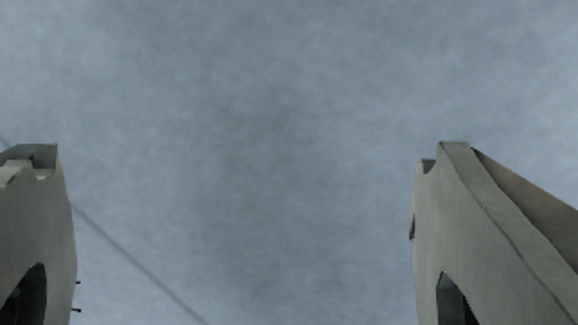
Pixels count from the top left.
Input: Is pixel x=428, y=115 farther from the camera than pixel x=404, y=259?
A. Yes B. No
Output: B.
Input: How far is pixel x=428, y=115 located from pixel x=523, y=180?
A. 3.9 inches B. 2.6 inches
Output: B.
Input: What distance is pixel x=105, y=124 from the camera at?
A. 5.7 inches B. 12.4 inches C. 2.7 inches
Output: A.
